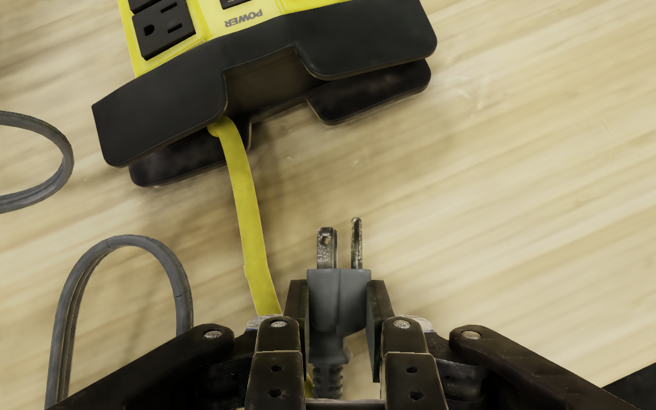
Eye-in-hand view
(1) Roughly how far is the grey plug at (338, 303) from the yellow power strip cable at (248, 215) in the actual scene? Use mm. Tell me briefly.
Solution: About 58 mm.
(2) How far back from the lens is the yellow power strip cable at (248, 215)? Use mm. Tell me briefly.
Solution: Its depth is about 192 mm.
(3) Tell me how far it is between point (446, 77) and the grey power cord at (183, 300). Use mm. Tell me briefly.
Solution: I'd say 172 mm.
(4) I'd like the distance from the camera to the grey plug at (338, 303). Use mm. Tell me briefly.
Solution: It's about 162 mm away.
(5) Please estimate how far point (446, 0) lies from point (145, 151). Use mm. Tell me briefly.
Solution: Approximately 183 mm.
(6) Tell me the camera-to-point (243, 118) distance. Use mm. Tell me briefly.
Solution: Around 227 mm.
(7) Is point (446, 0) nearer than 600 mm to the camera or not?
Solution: yes
